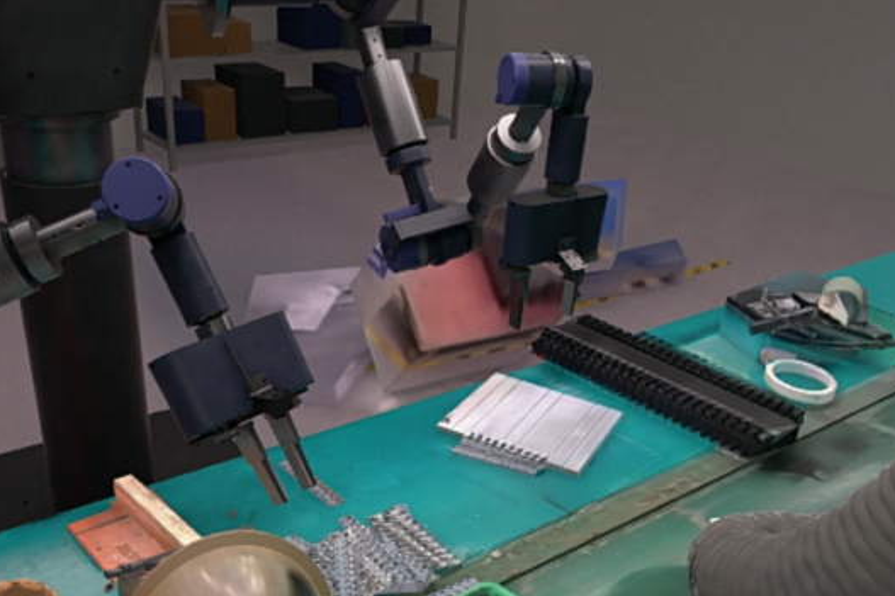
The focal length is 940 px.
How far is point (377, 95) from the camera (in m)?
1.380
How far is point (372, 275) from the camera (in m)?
2.824
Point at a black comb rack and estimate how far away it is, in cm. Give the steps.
Location: (639, 376)
Opposite edges: (543, 332), (793, 443)
Apparent size = √((793 − 543)² + (443 − 332)²) = 274 px
Physical size ≈ 39.1 cm
Distance = focal length × physical size ÷ apparent size = 940 × 39.1 ÷ 274 = 134.1 cm
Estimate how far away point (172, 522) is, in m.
0.957
